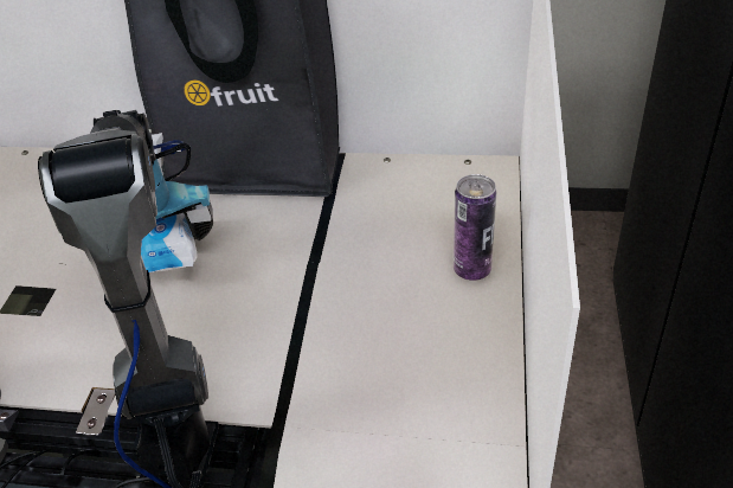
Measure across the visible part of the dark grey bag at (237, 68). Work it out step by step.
True size: about 32.1 cm
Endpoints: (136, 76), (334, 61)
Size in the image = sqrt((334 - 136)^2 + (76 - 61)^2) = 199 px
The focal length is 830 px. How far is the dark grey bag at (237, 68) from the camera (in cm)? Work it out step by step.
Distance from the camera = focal length * true size / size in the image = 830 * 32.1 / 199 = 133.9 cm
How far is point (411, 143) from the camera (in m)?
1.461
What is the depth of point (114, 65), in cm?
145.5
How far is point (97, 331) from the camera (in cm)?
121.6
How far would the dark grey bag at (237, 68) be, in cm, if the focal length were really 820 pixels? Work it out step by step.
Distance from the camera = focal length * true size / size in the image = 820 * 32.1 / 199 = 132.3 cm
